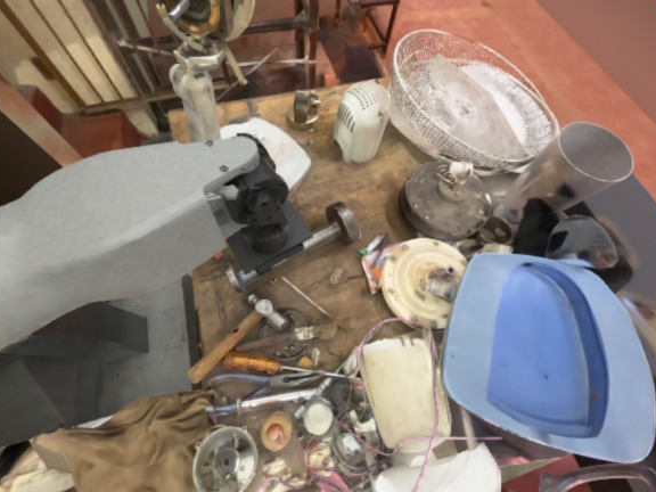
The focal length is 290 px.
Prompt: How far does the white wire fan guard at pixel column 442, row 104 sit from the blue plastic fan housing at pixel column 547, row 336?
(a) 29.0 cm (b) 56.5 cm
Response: b

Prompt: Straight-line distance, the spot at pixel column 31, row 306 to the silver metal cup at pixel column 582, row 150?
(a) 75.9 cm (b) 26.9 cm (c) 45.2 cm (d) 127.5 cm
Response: a

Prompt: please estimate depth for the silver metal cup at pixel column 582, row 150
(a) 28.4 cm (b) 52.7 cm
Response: b

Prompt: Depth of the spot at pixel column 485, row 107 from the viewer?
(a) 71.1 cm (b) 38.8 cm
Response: a

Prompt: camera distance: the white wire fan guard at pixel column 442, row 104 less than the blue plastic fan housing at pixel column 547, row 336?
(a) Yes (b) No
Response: b

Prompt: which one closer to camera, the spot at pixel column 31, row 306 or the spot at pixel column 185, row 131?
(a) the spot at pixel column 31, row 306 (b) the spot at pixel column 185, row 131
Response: a

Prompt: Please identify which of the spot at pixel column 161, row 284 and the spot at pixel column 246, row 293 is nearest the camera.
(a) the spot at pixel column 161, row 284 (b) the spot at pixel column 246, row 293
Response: a

